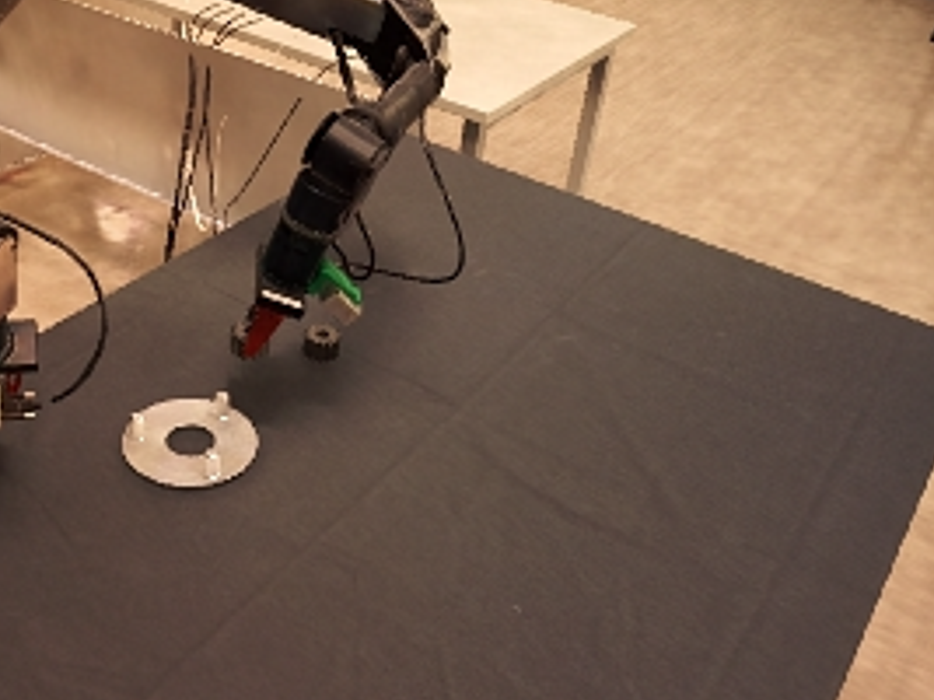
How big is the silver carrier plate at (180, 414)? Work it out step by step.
Actual size ≈ 13.6 cm
Edges: (123, 455), (255, 435)
Size in pixels = √((255 − 123)² + (455 − 435)²) = 134 px
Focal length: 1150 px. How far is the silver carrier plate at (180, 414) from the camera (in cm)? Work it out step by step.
Distance from the camera = focal length × actual size / size in pixels = 1150 × 13.6 / 134 = 116.7 cm
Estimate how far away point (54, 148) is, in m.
2.815
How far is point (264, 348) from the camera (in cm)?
121.3
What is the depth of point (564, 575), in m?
1.063
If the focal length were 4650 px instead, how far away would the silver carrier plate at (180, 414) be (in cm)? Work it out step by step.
Distance from the camera = focal length × actual size / size in pixels = 4650 × 13.6 / 134 = 471.9 cm
